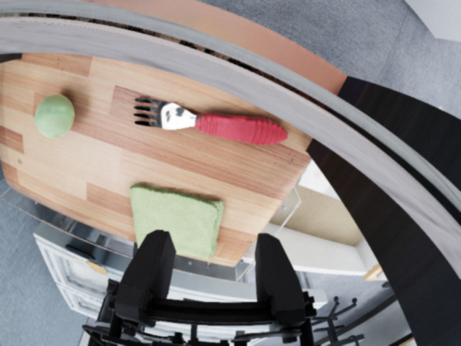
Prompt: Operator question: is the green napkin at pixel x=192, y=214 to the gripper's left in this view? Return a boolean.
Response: true

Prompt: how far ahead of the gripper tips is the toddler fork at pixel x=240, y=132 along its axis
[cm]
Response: 8.7cm.

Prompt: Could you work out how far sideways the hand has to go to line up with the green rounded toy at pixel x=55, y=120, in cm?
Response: Roughly 13.7cm left.

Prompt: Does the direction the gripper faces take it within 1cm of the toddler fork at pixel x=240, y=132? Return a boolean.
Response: false

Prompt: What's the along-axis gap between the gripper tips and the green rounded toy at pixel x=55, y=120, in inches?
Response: Around 2.5in forward.

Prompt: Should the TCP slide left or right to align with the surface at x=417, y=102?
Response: Right, that's it.

